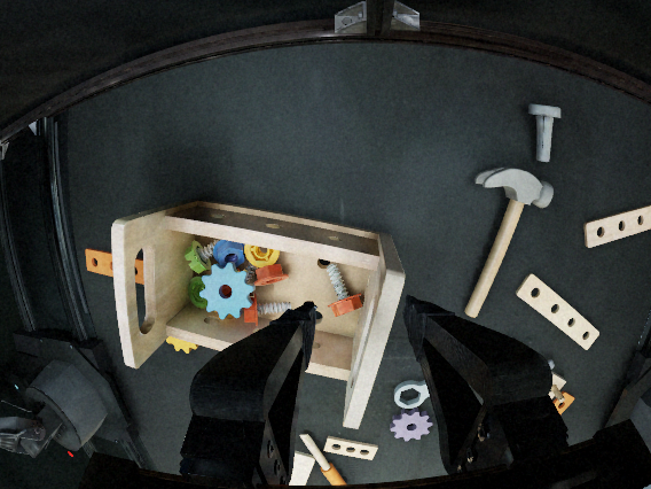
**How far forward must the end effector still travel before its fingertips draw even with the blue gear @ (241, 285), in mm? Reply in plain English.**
120 millimeters in the pointing direction.

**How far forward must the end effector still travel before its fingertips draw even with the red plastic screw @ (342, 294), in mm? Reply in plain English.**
124 millimeters in the pointing direction.

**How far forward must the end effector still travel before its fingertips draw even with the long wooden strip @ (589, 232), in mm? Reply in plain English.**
140 millimeters in the pointing direction.

